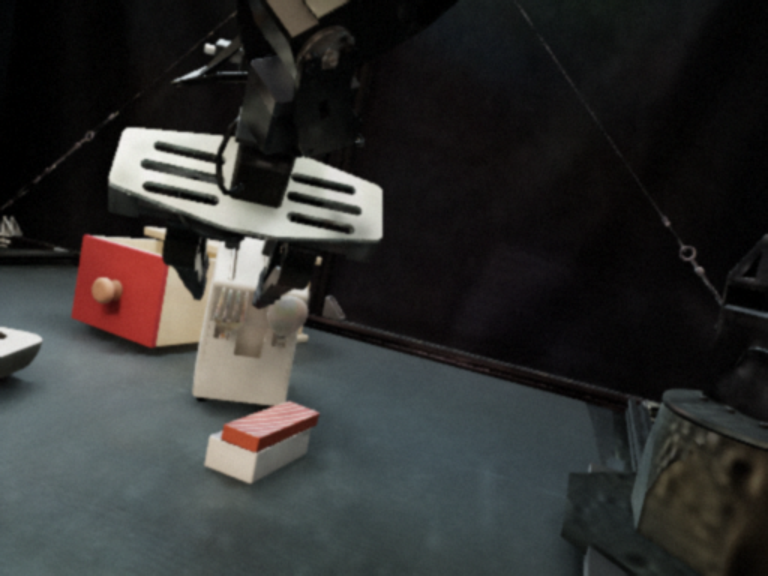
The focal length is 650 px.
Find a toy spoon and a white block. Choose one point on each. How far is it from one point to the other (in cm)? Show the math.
Toy spoon: at (294, 309), depth ≈ 49.1 cm
White block: at (236, 465), depth ≈ 39.5 cm
Difference across the image ≈ 9.4 cm
Depth difference = 49.1 - 39.5 = 9.6 cm
Total distance = sqrt(difference across the image^2 + depth difference^2) = sqrt(9.4^2 + 9.6^2) = 13.4 cm
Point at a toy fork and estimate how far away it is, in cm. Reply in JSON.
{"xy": [225, 329], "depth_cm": 50.3}
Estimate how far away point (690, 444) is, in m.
0.342
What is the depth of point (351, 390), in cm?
64.0
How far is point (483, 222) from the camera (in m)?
0.855
